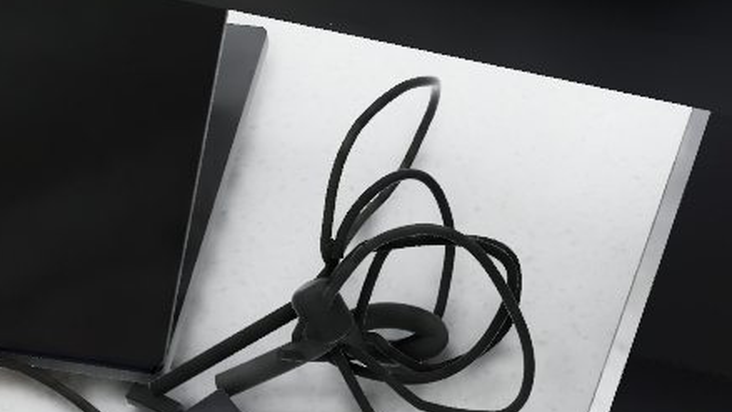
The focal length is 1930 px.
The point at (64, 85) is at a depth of 102.6 centimetres.
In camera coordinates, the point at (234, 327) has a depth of 101.5 centimetres.
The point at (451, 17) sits 39.5 centimetres from the camera.
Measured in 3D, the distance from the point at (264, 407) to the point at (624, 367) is 18.2 centimetres.
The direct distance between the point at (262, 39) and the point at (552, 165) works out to 18.3 centimetres.
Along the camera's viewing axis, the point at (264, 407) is 98.5 centimetres out.
